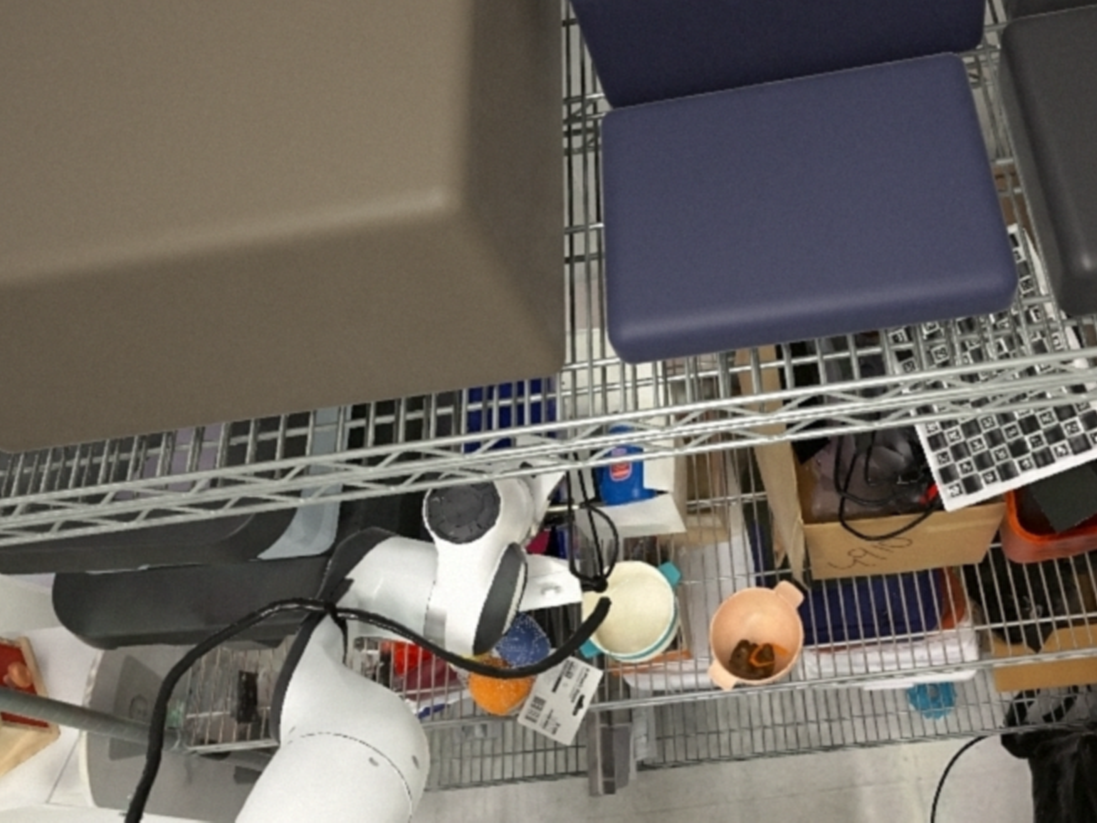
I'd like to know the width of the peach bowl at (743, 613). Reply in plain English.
About 0.120 metres across.
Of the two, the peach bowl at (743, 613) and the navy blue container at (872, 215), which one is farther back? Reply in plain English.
The peach bowl is farther.
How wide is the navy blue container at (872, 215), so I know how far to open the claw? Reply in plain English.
About 0.235 metres across.
